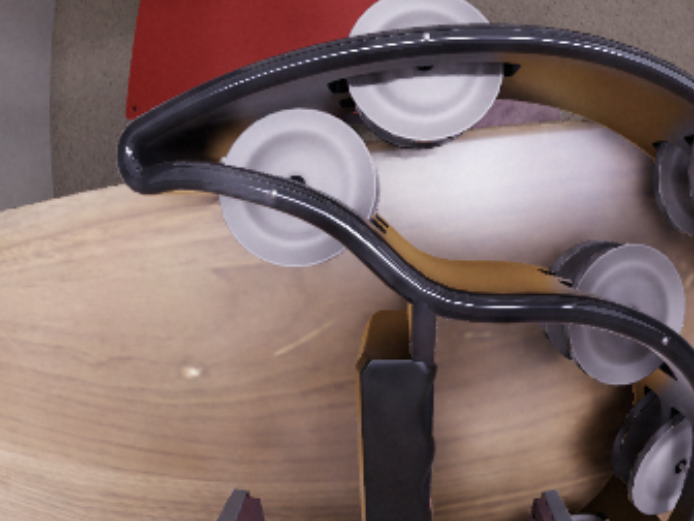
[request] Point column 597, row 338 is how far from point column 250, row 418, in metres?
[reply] 0.11 m
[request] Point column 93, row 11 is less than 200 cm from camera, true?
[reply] yes
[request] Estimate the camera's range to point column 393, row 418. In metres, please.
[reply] 0.09 m
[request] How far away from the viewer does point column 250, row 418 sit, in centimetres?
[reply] 14 cm
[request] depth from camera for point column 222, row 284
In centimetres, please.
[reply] 14 cm
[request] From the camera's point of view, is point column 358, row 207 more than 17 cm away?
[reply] no
